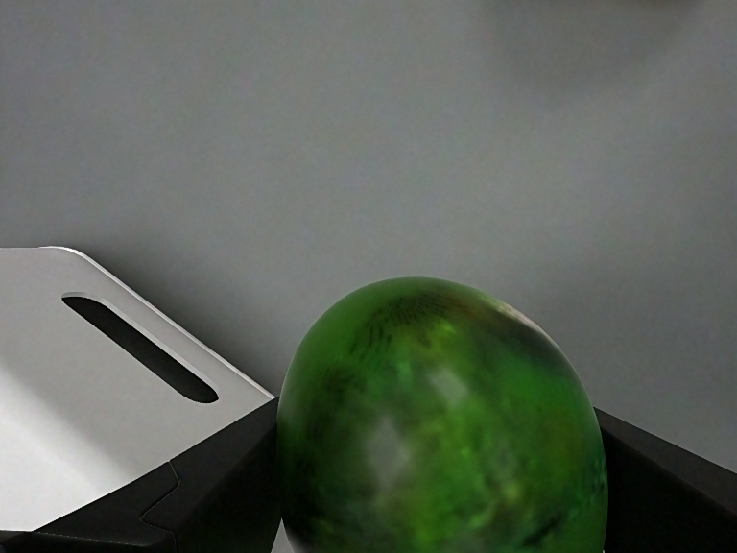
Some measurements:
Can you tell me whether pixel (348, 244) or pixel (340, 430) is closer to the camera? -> pixel (340, 430)
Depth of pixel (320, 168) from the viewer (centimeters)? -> about 21.9 cm
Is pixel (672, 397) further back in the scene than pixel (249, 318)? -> no
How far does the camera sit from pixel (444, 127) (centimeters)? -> about 20.8 cm
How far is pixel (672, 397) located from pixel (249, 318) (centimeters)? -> about 16.6 cm
